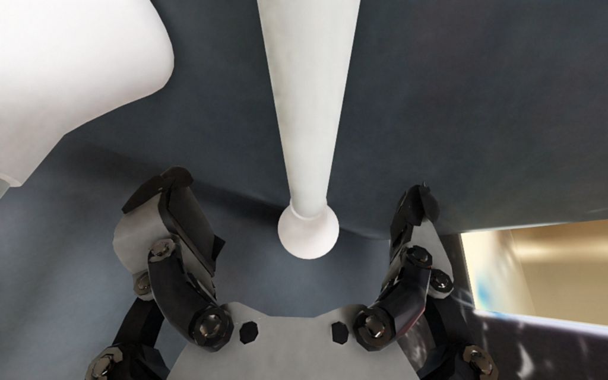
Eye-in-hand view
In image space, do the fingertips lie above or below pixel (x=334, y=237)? above
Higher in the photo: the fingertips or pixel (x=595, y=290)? the fingertips
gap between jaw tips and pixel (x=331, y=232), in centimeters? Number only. 9.5
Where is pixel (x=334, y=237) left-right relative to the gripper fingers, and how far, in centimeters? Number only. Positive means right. 3.3
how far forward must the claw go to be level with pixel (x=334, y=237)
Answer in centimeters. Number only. 2.0
